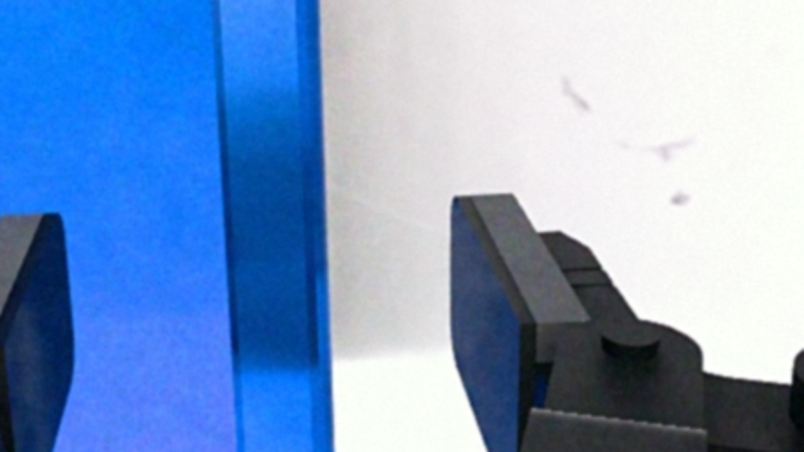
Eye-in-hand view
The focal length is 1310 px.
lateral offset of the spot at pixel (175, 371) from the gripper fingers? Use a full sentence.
The left-right offset of the spot at pixel (175, 371) with respect to the end effector is 1.9 cm left.
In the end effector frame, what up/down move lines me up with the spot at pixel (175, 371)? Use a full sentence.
In the gripper frame, the vertical correction needed to align with the spot at pixel (175, 371) is 10.0 cm down.
